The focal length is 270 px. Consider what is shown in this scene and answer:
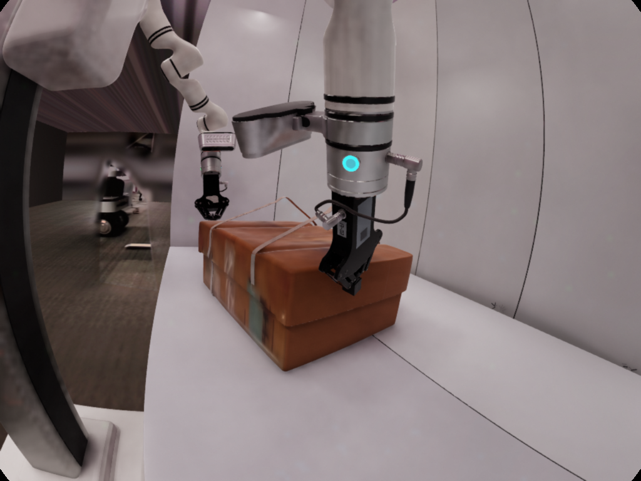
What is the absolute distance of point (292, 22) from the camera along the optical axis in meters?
0.889

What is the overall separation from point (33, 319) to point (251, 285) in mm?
473

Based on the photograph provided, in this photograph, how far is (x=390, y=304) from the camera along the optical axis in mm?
485

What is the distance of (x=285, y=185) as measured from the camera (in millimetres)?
1051

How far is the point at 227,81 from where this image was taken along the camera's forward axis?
849 mm

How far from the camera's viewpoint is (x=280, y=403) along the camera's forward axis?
0.912 feet

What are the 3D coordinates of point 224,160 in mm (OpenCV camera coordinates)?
(-351, -292, 920)

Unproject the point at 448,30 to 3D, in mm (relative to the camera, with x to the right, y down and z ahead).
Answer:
(466, -765, 700)

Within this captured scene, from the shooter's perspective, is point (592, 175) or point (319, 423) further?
point (592, 175)

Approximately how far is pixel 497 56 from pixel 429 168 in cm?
45.9

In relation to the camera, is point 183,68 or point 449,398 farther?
point 183,68

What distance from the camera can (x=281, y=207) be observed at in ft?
3.490

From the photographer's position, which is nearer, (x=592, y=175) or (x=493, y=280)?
(x=592, y=175)

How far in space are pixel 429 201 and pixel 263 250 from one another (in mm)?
667

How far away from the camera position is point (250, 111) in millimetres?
230

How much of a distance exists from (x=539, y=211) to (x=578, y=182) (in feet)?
0.427

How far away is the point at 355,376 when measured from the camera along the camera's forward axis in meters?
0.346
